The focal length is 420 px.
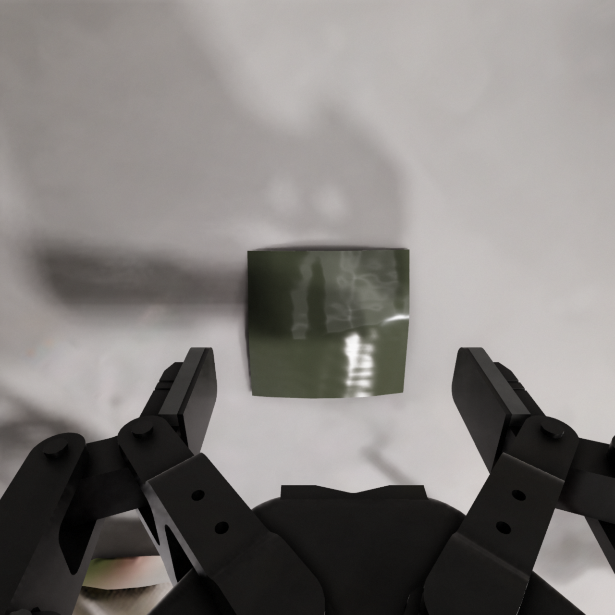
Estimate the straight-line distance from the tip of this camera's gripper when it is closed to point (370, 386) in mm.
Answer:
48

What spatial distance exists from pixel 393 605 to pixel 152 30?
0.672 ft

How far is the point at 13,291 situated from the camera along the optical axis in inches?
7.50

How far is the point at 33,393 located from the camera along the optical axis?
20.1cm

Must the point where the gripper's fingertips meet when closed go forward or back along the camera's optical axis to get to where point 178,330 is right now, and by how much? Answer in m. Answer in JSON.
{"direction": "forward", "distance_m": 0.040}

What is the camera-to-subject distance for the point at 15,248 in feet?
0.612

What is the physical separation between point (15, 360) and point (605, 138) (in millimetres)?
282

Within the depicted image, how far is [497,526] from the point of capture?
76 mm

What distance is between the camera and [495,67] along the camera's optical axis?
171 millimetres

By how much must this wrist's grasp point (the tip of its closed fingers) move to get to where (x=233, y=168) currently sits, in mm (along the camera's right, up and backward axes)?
(-42, 79, -26)

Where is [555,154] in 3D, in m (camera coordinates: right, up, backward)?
(0.106, 0.065, -0.178)

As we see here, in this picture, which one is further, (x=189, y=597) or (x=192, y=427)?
(x=192, y=427)

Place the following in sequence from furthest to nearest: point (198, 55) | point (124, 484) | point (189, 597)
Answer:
point (198, 55), point (124, 484), point (189, 597)

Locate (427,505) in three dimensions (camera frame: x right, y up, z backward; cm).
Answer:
(2.4, -4.0, -8.5)

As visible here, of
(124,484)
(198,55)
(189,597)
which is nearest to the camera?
(189,597)

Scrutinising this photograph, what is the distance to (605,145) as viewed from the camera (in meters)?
0.177

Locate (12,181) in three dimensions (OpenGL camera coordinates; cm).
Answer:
(-12.8, 5.4, -18.1)

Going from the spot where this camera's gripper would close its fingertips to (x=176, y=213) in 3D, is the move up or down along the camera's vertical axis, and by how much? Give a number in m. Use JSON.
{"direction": "up", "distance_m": 0.061}

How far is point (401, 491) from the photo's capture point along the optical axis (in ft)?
0.293

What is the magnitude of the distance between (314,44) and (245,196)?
2.63 inches

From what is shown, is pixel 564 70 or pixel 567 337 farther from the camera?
pixel 567 337

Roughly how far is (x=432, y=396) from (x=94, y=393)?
162 millimetres

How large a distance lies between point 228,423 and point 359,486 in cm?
7.3

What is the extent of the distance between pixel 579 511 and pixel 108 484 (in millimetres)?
115

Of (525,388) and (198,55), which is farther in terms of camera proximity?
(525,388)

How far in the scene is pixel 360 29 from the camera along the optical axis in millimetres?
168

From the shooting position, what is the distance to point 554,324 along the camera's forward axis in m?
0.193
